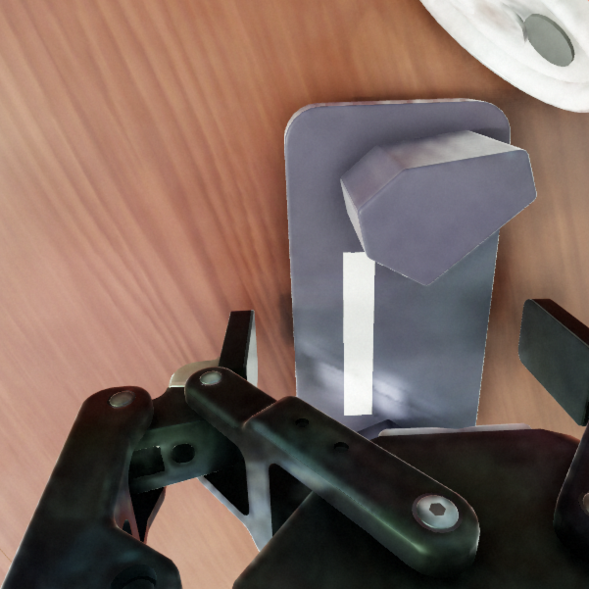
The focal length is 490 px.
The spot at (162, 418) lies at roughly 10.6 centimeters from the camera.
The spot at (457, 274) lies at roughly 14.6 centimeters from the camera.
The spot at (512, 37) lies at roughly 10.7 centimeters from the camera.
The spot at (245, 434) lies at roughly 9.2 centimeters from the camera.
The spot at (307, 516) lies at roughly 7.7 centimeters from the camera.
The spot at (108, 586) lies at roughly 6.5 centimeters from the camera.
